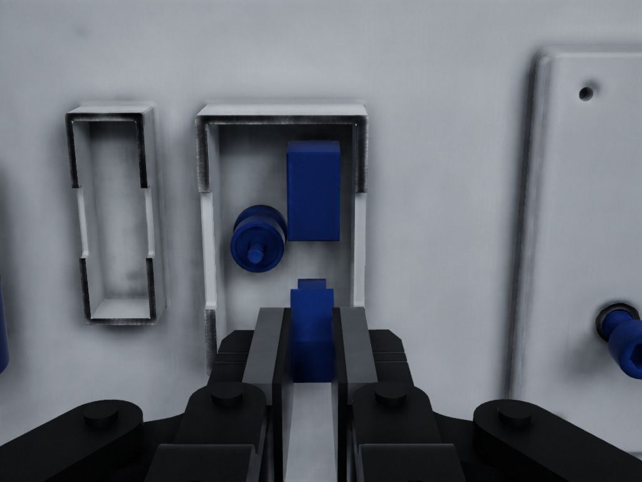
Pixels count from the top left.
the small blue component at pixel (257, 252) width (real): 1.4 cm
